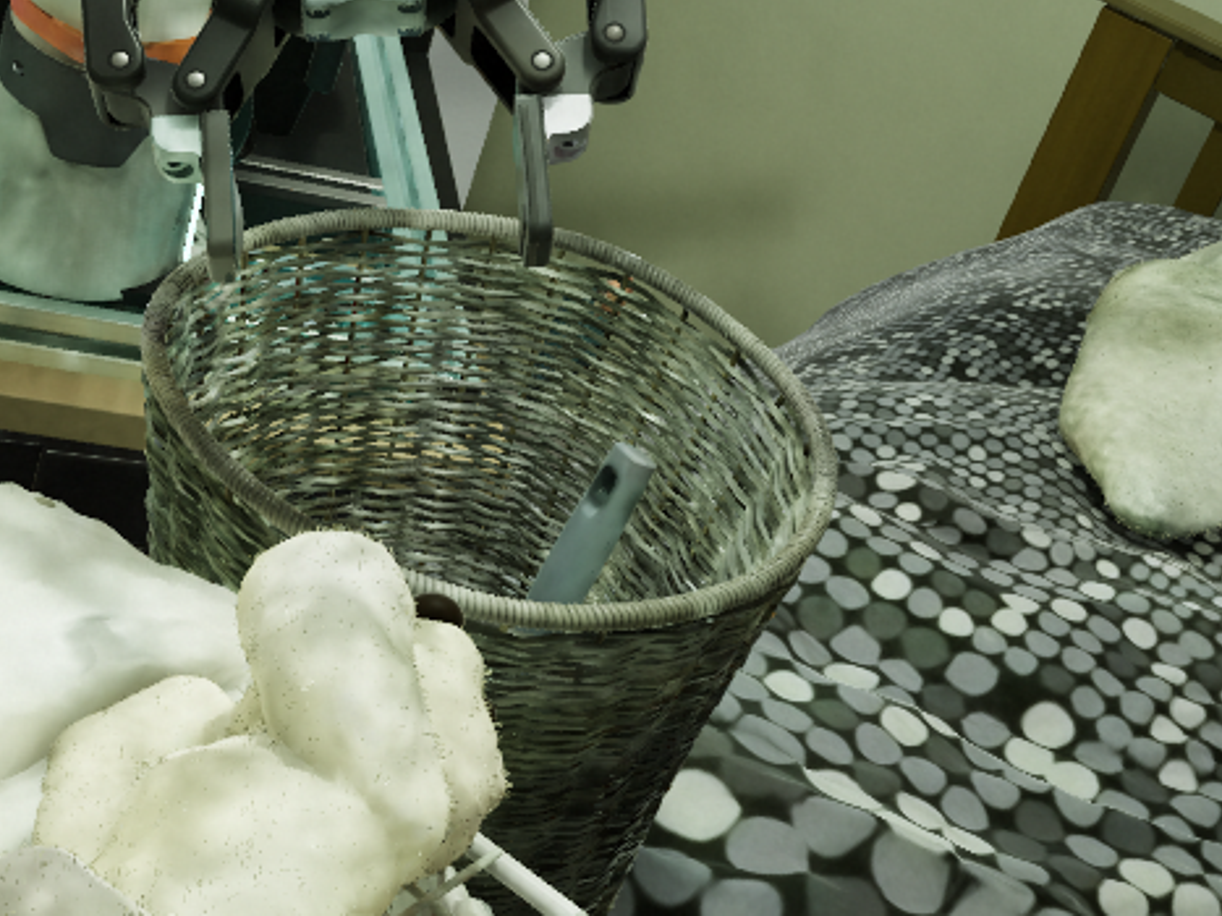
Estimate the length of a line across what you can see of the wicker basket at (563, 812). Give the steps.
Physical size ≈ 28.1 cm
Edge pixels: (188, 259), (735, 673)
Apparent size = √((735 − 188)² + (673 − 259)²) = 686 px
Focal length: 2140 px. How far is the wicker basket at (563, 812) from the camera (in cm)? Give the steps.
Distance from the camera = focal length × physical size / apparent size = 2140 × 28.1 / 686 = 87.7 cm
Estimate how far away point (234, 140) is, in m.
1.319
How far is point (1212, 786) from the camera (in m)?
1.238
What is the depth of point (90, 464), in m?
1.245
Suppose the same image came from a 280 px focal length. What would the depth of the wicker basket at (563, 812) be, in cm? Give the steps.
Distance from the camera = focal length × physical size / apparent size = 280 × 28.1 / 686 = 11.5 cm
